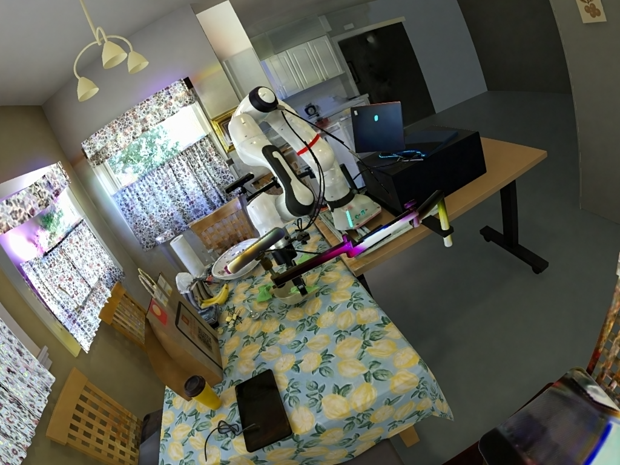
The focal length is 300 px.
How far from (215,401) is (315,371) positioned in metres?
0.346

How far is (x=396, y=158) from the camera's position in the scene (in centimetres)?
126.5

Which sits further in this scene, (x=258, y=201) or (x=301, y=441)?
(x=258, y=201)

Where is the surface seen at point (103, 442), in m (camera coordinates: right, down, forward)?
(-0.939, 0.956, 0.908)

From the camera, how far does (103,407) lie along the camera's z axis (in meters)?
1.050

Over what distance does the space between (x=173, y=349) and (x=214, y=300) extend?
550 millimetres

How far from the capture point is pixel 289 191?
35.76 inches

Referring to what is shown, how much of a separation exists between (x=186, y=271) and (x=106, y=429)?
65.35 inches

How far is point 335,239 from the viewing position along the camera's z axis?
1.344 meters

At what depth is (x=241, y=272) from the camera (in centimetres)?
148.6

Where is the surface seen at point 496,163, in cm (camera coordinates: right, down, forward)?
(93.2, -34.6, 127.9)

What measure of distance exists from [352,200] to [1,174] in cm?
200.5

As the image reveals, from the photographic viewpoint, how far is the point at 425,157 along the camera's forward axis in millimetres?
1131

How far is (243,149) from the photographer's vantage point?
95.2 cm

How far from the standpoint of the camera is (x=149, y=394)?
5.275 ft

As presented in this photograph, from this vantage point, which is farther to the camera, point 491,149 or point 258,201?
point 491,149

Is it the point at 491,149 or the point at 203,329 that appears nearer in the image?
the point at 203,329
